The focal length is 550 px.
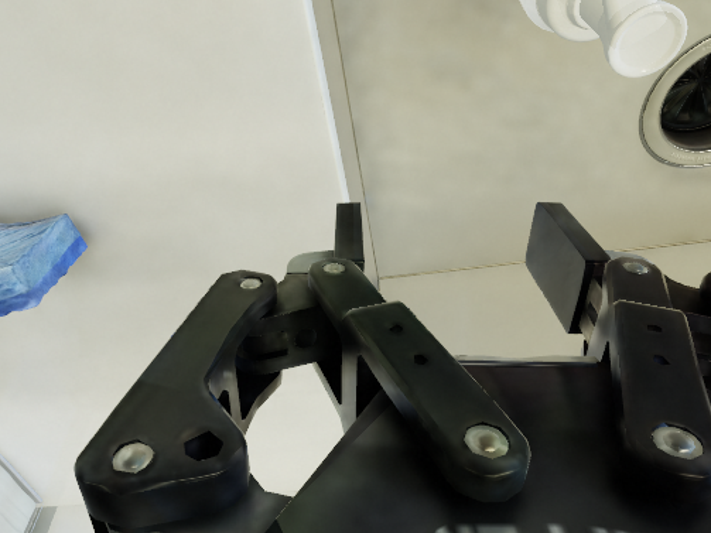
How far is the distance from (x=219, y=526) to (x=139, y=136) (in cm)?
20.7

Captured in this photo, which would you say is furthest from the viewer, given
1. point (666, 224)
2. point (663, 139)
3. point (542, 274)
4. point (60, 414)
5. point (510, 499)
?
point (666, 224)

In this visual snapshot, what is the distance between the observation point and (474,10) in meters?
0.369

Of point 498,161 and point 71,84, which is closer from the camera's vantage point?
point 71,84

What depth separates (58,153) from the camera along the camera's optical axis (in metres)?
0.246

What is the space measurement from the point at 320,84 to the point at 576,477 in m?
0.189

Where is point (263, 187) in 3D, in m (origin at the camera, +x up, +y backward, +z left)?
(0.038, -0.262, 0.045)

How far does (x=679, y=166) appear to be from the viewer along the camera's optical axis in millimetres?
466

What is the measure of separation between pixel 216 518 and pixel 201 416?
1.4 cm

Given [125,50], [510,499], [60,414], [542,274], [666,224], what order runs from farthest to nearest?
[666,224]
[60,414]
[125,50]
[542,274]
[510,499]

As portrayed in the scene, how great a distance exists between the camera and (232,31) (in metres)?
0.212

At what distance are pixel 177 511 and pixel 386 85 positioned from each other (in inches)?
14.58

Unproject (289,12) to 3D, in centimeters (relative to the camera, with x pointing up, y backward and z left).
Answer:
(9.7, -20.7, 2.6)

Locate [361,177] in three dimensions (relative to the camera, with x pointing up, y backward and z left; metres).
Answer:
(0.074, -0.454, -0.004)

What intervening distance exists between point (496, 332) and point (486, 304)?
0.033 m

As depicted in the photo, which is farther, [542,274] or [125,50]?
[125,50]

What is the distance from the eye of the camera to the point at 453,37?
38.1cm

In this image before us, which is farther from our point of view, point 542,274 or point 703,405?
point 542,274

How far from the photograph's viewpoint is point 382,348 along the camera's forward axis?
0.090 m

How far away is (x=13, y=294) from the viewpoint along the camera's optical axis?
219 mm

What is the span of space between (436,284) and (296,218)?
0.268 metres

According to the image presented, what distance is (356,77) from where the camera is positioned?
396 mm

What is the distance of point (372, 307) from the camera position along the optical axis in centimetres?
10.1
